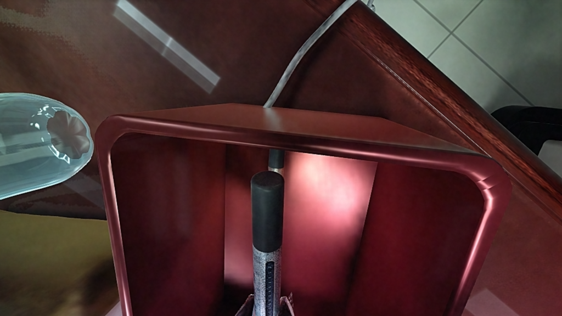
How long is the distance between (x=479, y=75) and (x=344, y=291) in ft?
2.818

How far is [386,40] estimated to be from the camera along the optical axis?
110mm

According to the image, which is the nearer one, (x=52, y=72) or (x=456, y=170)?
(x=456, y=170)

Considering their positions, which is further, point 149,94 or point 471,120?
point 149,94

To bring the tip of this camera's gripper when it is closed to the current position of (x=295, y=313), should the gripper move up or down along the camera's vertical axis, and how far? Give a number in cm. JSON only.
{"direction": "down", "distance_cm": 5.0}

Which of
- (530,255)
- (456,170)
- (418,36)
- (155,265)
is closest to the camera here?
(456,170)

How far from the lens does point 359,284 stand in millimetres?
129

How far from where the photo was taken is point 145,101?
0.454 ft

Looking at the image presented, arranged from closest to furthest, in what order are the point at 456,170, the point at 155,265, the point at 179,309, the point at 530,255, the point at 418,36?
1. the point at 456,170
2. the point at 155,265
3. the point at 179,309
4. the point at 530,255
5. the point at 418,36

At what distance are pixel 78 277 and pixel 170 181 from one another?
7.5 centimetres

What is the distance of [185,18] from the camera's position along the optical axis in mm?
121

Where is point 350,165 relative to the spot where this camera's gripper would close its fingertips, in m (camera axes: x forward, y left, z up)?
(0.034, -0.045, 0.059)

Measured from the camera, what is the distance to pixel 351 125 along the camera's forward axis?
7.2cm

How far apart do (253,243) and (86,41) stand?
0.160m

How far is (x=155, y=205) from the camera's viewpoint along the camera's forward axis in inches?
3.07

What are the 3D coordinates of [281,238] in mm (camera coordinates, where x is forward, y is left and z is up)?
(65, 0, -23)

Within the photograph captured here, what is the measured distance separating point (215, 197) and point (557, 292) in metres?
0.206

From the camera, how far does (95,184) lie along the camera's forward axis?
0.533ft

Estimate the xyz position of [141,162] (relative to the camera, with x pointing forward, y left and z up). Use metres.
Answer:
(0.069, 0.043, -0.001)

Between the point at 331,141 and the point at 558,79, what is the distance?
1044 mm

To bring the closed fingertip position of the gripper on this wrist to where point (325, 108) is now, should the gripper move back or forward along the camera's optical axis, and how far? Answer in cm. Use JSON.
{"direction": "forward", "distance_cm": 3.1}

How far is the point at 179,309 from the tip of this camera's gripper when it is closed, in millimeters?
45

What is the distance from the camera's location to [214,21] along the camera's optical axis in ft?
0.391

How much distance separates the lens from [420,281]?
0.218 ft

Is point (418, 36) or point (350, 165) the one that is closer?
point (350, 165)

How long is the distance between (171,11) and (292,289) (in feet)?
0.621

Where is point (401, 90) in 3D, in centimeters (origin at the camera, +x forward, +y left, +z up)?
(11.4, -6.2, 3.5)
